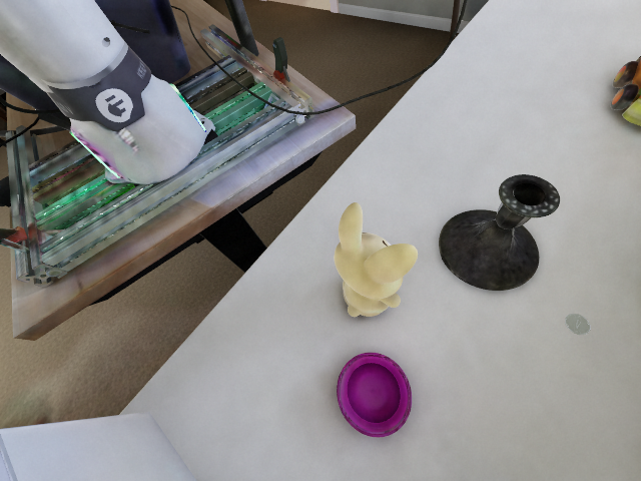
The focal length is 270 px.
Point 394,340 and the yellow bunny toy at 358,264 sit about 0.109 metres from each other.
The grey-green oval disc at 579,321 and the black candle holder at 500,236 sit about 0.096 metres from each other.
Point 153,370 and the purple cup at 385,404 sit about 1.280 metres from each other.
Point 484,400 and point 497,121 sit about 0.348 metres from each other.
